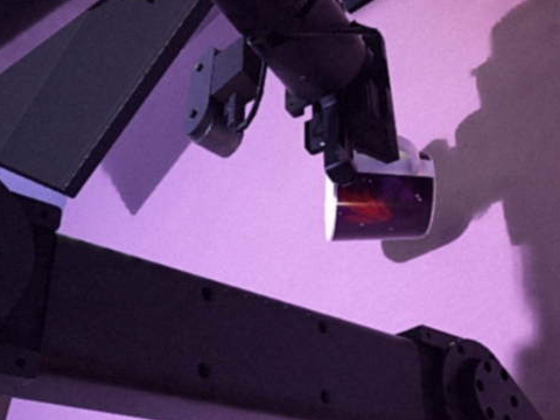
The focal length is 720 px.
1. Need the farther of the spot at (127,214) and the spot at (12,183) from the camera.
It's the spot at (12,183).
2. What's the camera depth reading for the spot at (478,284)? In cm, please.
53.6 centimetres.
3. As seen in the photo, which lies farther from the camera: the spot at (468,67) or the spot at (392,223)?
The spot at (468,67) is more distant.
